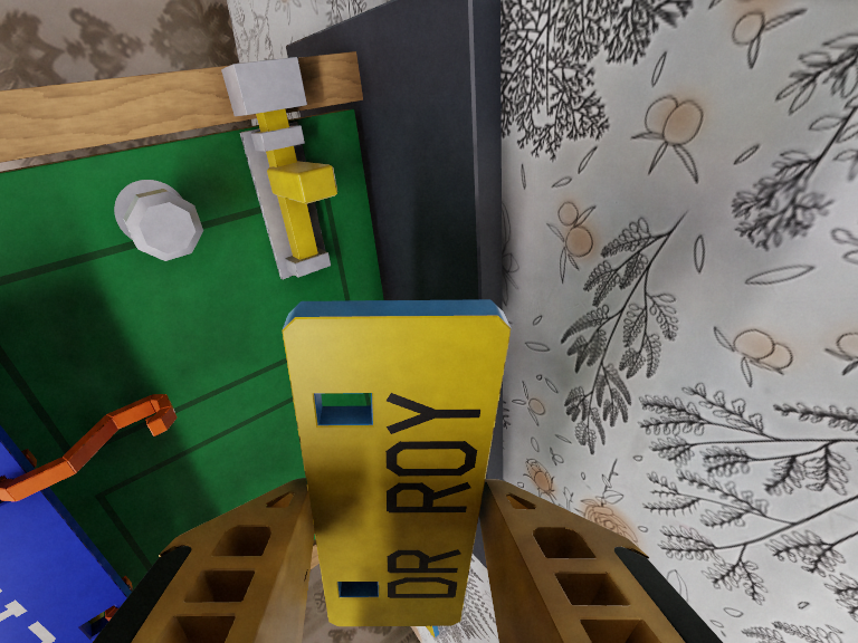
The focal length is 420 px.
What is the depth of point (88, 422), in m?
0.18
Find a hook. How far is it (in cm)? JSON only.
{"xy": [144, 410], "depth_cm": 15.9}
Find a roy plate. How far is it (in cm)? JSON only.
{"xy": [372, 539], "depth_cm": 11.9}
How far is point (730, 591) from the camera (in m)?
0.16
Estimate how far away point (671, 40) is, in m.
0.11
